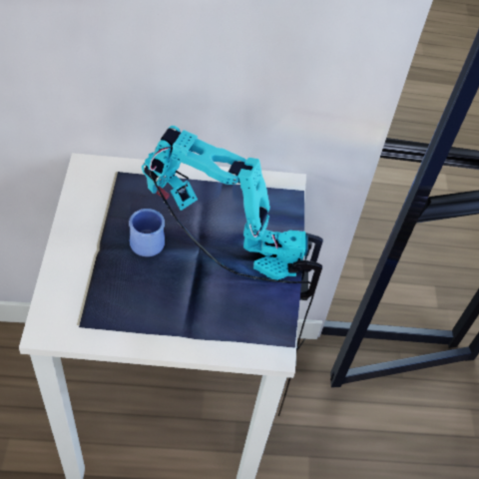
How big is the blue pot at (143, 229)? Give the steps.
True size ≈ 9.4 cm
Edge pixels: (146, 208), (146, 256)
Size in the image = 256 − 208 = 48 px
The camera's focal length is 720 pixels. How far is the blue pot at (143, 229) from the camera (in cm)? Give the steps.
Depth = focal length × true size / size in the image = 720 × 9.4 / 48 = 141.0 cm
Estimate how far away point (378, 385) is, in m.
2.189
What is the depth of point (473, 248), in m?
2.579
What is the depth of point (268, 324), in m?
1.398
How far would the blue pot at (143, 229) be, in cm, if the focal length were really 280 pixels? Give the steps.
Depth = focal length × true size / size in the image = 280 × 9.4 / 48 = 54.8 cm
